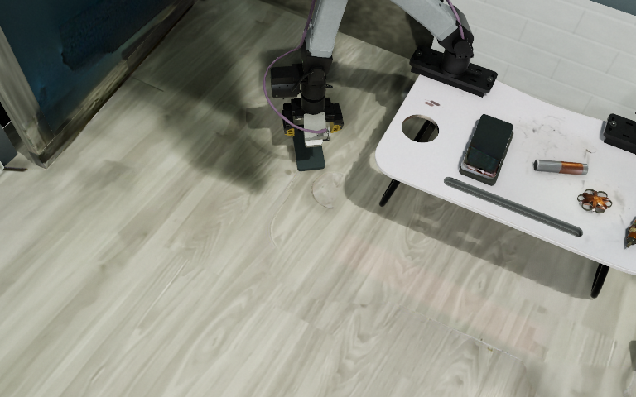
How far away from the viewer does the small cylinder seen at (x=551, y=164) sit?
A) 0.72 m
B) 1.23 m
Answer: B)
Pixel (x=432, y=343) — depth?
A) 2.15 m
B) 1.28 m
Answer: B)
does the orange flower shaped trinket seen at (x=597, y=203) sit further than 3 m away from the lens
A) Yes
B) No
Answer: B)
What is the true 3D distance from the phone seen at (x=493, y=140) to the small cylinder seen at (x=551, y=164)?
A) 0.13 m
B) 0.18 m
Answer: A)
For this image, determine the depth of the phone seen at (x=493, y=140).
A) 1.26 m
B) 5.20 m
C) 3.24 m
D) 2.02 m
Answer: A)
